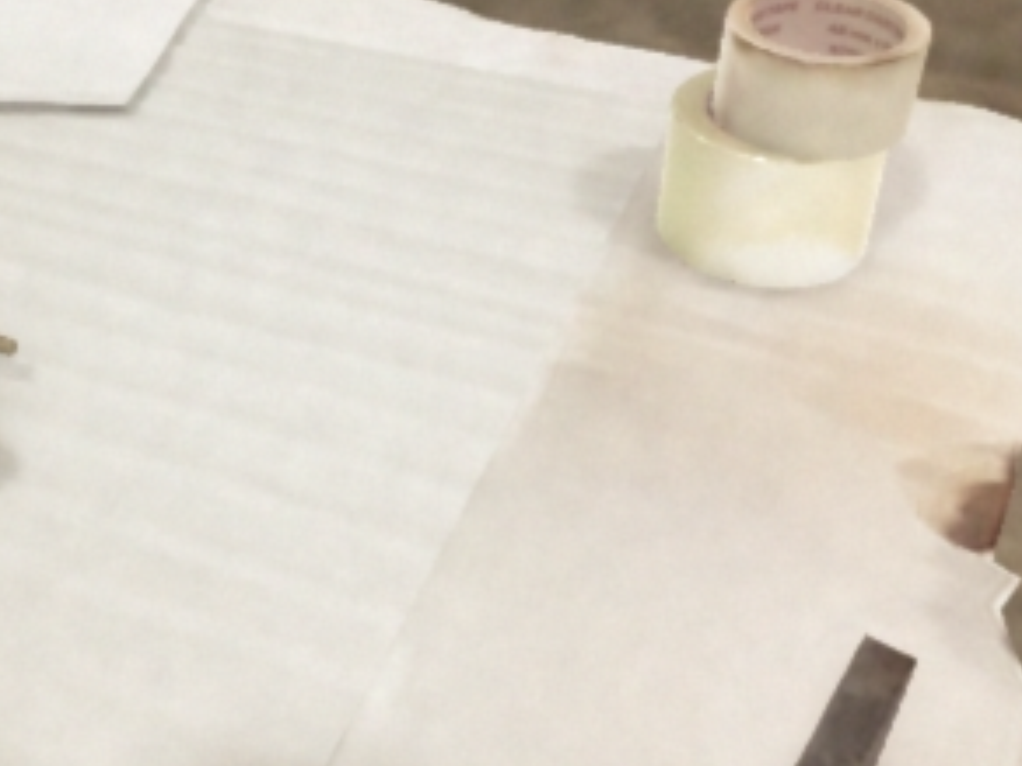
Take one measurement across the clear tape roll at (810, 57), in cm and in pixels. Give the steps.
Physical size ≈ 8.8 cm
Opposite edges: (721, 54), (916, 86)
Size in pixels = √((916 − 721)² + (86 − 54)²) = 198 px
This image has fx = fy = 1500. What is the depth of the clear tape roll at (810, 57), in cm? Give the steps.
Distance from the camera = focal length × physical size ÷ size in pixels = 1500 × 8.8 ÷ 198 = 66.7 cm
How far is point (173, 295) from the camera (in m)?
0.745
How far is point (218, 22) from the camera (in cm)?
100.4
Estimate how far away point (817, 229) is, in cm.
72.0
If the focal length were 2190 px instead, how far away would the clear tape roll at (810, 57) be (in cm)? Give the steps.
Distance from the camera = focal length × physical size ÷ size in pixels = 2190 × 8.8 ÷ 198 = 97.3 cm
